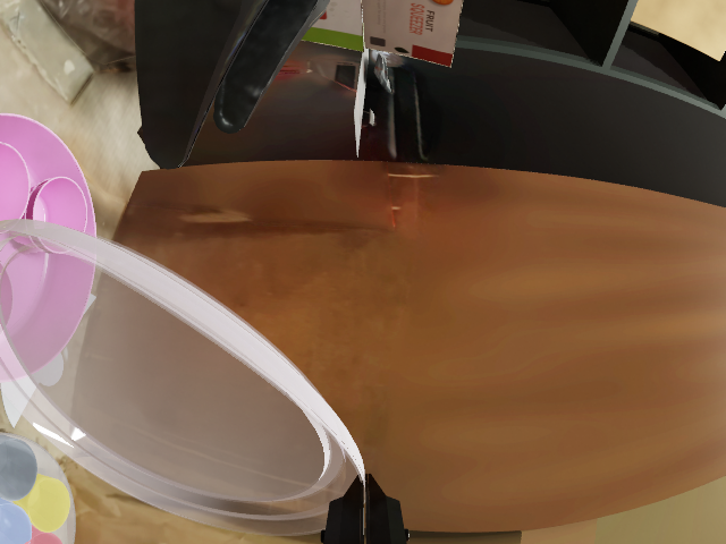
You're looking through the wrist camera. How would you move to aim straight at the yellow cup at (53, 507)? I need it in mm. Getting the TCP in line with the yellow cup at (53, 507) takes 379 mm to the left and 190 mm down.
if the hand moves 60 mm straight ahead, does it still fall short of the yellow cup at (53, 507) Yes.
